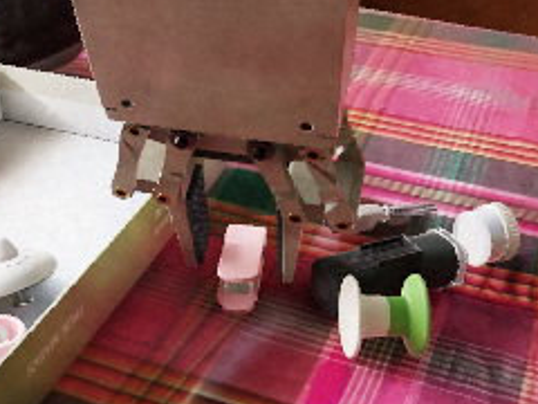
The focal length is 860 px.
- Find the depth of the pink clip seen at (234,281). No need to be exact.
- 15in.
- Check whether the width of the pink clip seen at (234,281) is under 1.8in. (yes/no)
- Yes.
